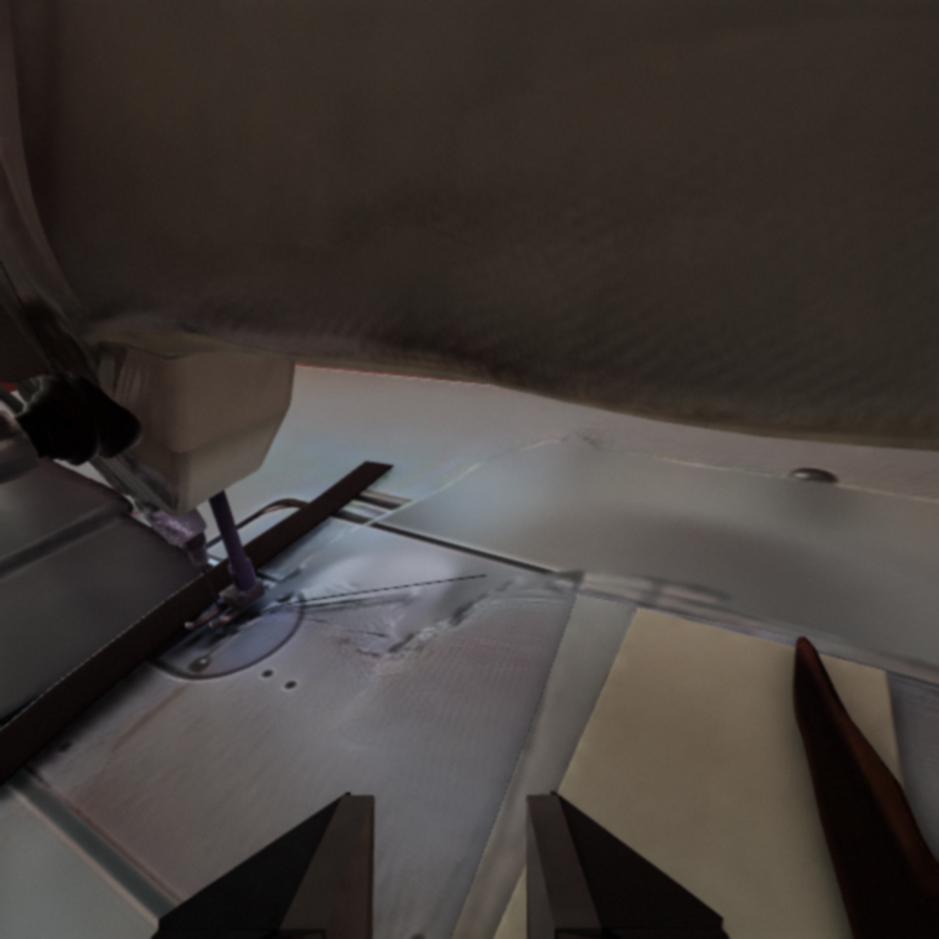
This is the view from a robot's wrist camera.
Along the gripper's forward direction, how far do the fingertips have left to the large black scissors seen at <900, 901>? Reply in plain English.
In the pointing direction, the distance still to close between the jaws and the large black scissors seen at <900, 901> is 2.7 centimetres.
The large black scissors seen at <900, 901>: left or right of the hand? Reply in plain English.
Measured against the claw, the large black scissors seen at <900, 901> lie right.
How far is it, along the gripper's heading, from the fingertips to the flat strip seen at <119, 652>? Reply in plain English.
The forward offset of the flat strip seen at <119, 652> from the gripper's fingertips along the approach axis is 13.2 centimetres.
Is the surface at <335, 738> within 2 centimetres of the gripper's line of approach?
Nope.
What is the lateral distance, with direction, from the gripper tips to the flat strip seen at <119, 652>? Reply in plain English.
The side offset from the fingertips to the flat strip seen at <119, 652> works out to 14.5 centimetres to the left.
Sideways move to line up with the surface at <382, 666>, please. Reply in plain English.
The sideways correction needed to align the end effector with the surface at <382, 666> is 3.2 centimetres to the left.
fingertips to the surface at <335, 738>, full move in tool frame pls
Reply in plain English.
Using the gripper's own axes, the move from the fingertips to the surface at <335, 738> is 4.4 centimetres to the left, 1.0 centimetres down and 9.5 centimetres forward.
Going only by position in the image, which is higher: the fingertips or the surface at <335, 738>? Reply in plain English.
The surface at <335, 738> is higher in the image.
